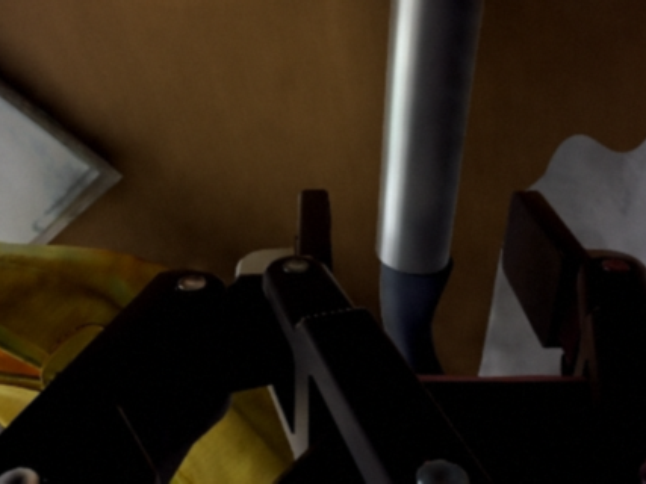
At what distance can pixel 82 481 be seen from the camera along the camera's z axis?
82 mm

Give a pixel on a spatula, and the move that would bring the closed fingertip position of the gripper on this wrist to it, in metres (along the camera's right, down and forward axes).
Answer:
(439, 91), offset (0.006, -0.033, -0.002)

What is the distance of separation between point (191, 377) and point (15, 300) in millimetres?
111

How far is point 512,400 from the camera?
99 millimetres

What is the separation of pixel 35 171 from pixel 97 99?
0.111 ft

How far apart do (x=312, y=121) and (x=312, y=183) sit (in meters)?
0.025

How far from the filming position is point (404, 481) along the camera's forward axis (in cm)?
7.6

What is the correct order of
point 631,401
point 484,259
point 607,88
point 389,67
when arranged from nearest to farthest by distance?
point 631,401
point 389,67
point 607,88
point 484,259

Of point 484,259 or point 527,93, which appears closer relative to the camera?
point 527,93

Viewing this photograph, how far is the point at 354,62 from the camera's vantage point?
206mm

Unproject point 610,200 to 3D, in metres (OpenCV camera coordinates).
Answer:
(0.093, -0.014, 0.226)

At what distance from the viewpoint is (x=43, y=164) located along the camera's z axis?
23.0 centimetres

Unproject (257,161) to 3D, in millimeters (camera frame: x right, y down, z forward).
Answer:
(-22, -27, 234)

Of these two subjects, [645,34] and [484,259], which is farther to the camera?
[484,259]

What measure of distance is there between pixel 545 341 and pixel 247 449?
0.383 feet

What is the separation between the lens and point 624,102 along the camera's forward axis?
206 mm

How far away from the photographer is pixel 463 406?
0.320ft

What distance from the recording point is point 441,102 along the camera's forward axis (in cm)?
17.5
